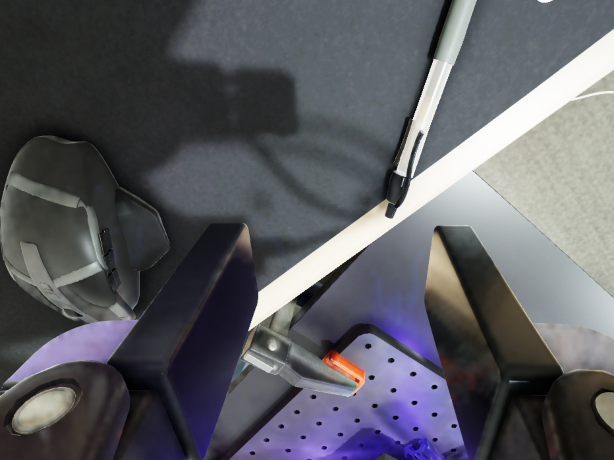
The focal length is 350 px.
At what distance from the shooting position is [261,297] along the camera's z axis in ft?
0.844

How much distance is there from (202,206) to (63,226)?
6.8 centimetres

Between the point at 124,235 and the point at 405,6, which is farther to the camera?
the point at 124,235

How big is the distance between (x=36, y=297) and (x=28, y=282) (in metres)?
0.019

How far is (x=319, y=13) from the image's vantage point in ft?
0.570

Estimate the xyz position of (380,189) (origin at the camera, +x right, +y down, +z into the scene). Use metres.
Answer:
(0.045, -0.024, 0.208)

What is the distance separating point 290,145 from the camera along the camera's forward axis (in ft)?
0.668

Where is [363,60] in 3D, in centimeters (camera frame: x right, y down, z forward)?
(3.0, -8.7, 18.0)

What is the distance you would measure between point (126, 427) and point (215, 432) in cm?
38.7

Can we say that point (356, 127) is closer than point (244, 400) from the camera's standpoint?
Yes

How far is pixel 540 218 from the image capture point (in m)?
0.963

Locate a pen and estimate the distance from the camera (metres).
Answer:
[421, 121], 0.179 metres

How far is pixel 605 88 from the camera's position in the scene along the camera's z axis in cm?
80.0

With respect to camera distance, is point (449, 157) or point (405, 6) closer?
point (405, 6)

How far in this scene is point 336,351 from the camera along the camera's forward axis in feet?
0.973

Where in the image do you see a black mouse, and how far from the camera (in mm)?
[65,198], 197 mm

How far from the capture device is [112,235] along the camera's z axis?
8.66 inches

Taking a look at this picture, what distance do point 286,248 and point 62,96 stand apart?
14.6cm

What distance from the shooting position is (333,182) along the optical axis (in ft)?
0.689
